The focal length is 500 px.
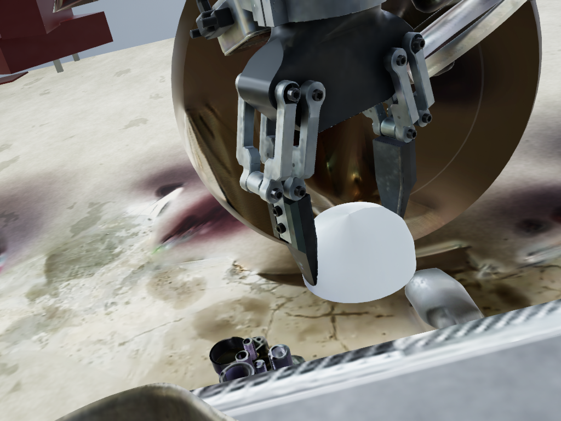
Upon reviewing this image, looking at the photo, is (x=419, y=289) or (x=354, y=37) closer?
(x=354, y=37)

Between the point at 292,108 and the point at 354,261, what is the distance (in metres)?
0.091

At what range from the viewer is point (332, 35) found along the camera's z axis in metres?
0.214

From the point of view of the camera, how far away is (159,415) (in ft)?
0.653

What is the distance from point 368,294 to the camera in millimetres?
264

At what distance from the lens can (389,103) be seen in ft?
0.929

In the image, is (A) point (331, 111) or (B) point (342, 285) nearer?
(A) point (331, 111)

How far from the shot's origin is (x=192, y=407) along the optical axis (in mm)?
186

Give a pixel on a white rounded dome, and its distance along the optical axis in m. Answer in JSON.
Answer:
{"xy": [353, 257], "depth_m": 0.260}

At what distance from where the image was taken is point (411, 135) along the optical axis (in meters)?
0.267

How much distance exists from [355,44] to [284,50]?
38 millimetres

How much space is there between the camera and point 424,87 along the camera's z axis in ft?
0.835

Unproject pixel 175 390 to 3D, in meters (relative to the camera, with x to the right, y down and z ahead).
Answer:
(-0.041, 0.069, 0.194)

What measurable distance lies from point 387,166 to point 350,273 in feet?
0.220

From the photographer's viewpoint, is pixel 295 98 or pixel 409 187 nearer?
pixel 295 98

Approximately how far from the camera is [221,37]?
0.276m

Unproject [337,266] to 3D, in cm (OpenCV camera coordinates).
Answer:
(3.0, 2.9, 26.2)

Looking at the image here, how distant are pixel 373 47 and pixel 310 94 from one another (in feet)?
0.153
